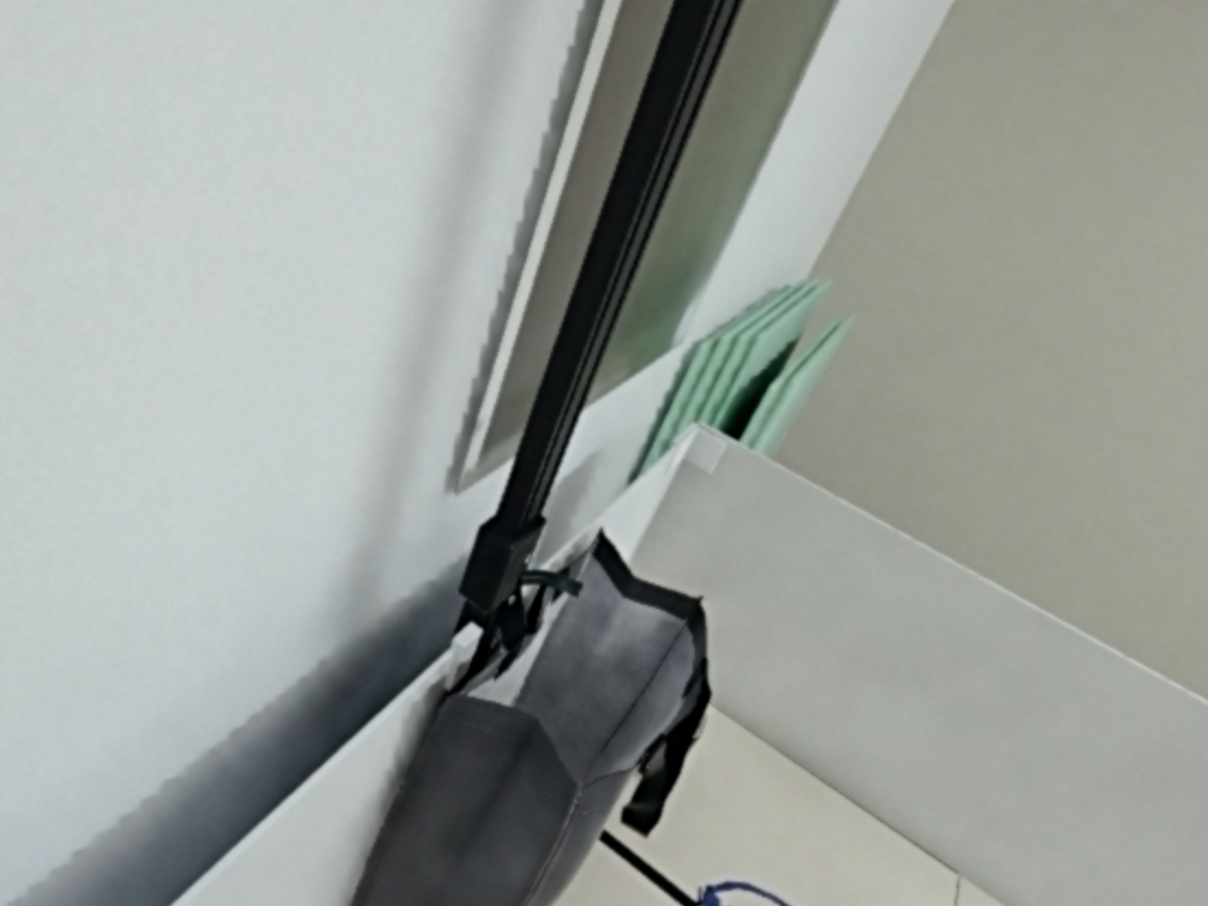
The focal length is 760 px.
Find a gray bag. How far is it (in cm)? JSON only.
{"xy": [457, 887], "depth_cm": 66.2}
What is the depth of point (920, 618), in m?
0.96
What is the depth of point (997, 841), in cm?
101.3
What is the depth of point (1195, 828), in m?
0.88
